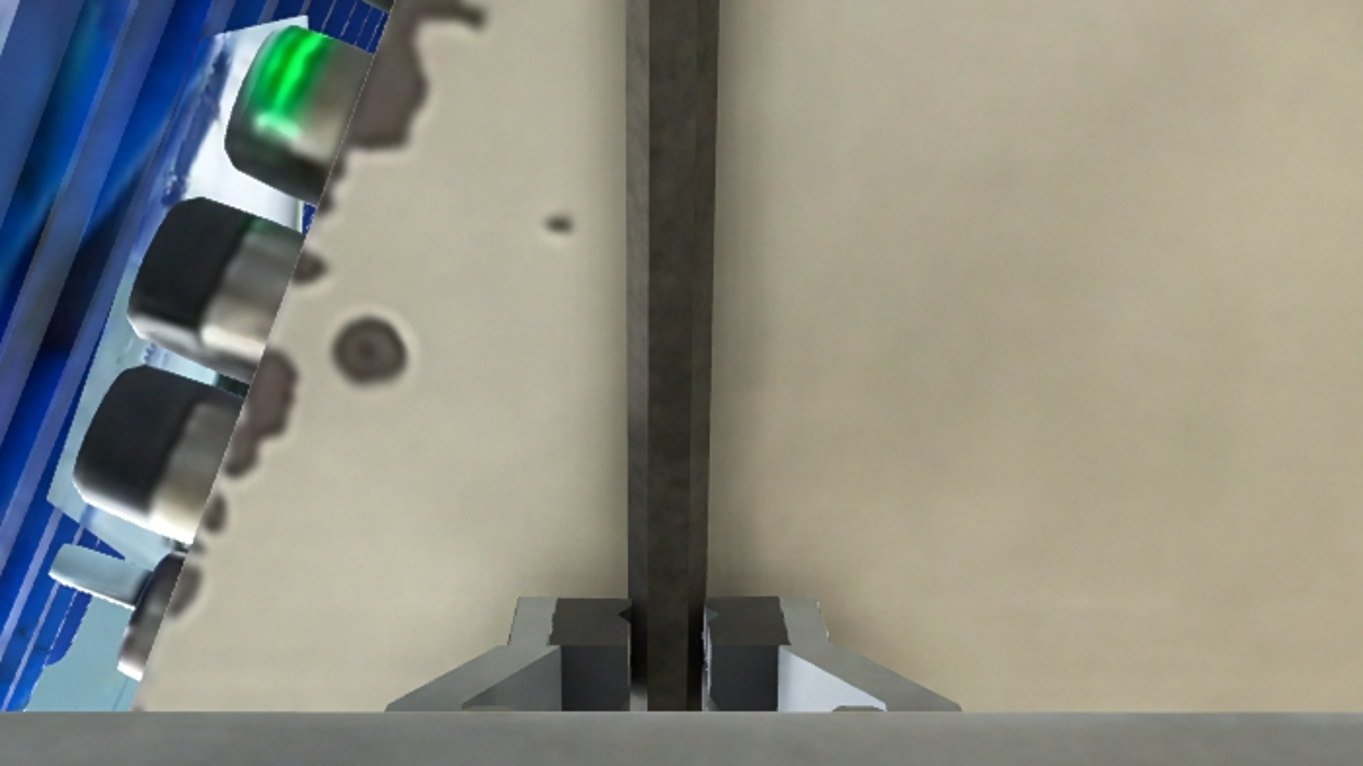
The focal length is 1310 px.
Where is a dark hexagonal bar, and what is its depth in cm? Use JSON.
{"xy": [663, 162], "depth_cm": 14.4}
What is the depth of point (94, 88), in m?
0.238
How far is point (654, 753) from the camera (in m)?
0.113
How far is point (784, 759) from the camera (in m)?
0.112
